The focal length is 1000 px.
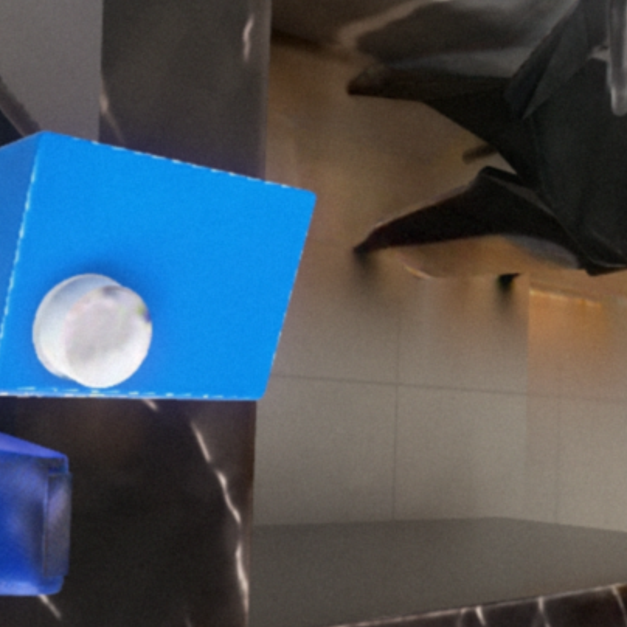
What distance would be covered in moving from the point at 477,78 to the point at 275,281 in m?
1.566

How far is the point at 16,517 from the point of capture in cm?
37.7

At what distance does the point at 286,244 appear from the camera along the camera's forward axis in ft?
0.977

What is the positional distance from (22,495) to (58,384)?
0.447 ft

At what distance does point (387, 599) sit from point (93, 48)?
0.772 meters

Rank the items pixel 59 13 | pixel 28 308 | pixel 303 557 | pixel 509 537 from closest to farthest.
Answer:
pixel 28 308, pixel 59 13, pixel 303 557, pixel 509 537

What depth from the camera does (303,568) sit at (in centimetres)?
121.1

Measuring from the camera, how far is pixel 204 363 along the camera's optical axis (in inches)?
11.42

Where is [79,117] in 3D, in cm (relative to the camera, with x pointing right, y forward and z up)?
(-8.4, 35.9, 7.0)

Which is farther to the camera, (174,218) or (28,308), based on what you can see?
(174,218)

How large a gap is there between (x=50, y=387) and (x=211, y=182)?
2.77 inches

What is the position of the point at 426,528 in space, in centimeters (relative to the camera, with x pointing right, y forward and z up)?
(20.6, 182.9, -39.4)

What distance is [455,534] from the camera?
1744 millimetres

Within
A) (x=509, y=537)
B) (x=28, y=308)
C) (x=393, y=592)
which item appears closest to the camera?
(x=28, y=308)

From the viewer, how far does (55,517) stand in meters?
0.375

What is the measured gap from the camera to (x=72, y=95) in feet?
1.151

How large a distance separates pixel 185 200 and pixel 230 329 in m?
0.043

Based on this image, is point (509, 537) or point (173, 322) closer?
point (173, 322)

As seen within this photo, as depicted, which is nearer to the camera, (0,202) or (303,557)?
(0,202)

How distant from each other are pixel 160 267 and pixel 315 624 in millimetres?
512

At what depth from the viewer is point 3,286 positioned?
0.245 m

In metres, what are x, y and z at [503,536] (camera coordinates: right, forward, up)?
(0.334, 1.764, -0.392)

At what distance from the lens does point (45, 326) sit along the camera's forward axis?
24.8 centimetres
